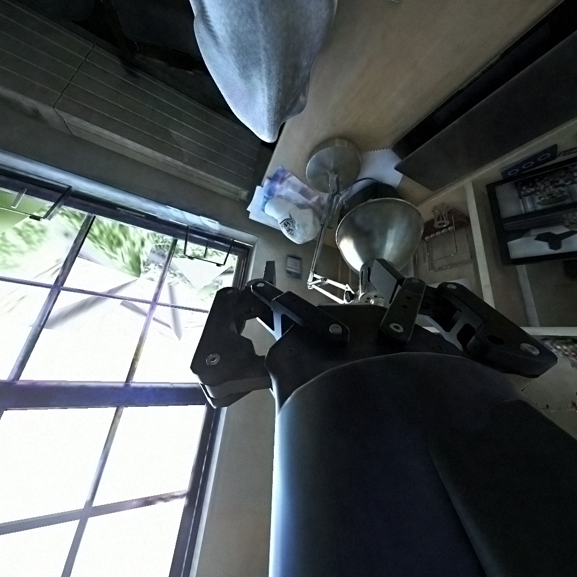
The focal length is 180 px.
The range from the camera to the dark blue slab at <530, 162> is 49.3 centimetres.
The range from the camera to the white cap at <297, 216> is 76.6 centimetres.
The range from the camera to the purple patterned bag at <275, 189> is 70.2 centimetres.
